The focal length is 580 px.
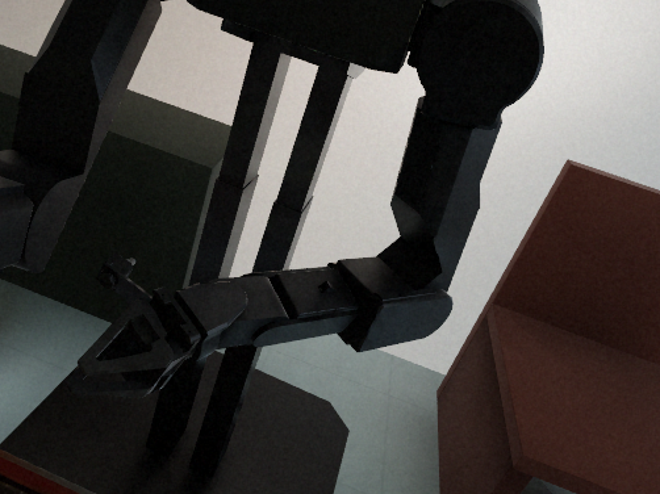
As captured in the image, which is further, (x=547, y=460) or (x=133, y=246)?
(x=133, y=246)

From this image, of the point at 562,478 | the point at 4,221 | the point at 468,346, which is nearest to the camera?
the point at 4,221

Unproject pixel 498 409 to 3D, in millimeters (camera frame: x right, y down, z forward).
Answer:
(390, 380, 1438)

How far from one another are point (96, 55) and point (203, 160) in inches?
35.98

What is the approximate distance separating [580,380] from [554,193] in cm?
47.9

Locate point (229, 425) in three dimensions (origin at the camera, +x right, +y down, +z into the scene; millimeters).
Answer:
(-184, 321, 1045)

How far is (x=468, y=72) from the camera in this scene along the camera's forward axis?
59.9 centimetres

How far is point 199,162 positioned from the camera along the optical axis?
1.46 m

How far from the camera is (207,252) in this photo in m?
0.91

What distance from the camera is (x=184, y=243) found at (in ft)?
5.11

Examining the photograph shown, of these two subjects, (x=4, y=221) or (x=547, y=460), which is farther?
(x=547, y=460)

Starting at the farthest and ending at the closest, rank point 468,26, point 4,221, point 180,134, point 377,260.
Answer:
point 180,134, point 377,260, point 468,26, point 4,221

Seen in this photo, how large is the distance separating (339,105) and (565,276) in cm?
113.0

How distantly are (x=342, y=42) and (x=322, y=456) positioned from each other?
3.045ft

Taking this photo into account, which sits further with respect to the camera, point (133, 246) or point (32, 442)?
point (133, 246)

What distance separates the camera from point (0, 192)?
462 millimetres

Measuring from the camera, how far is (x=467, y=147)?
0.66 m

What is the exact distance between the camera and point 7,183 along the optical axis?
0.48 metres

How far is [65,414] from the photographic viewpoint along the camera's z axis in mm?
1112

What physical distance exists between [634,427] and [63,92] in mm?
1441

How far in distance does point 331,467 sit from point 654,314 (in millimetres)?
1027

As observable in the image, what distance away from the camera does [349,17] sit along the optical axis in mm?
600

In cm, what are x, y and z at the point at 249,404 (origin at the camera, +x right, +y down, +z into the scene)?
(-18.6, 35.4, 131.2)
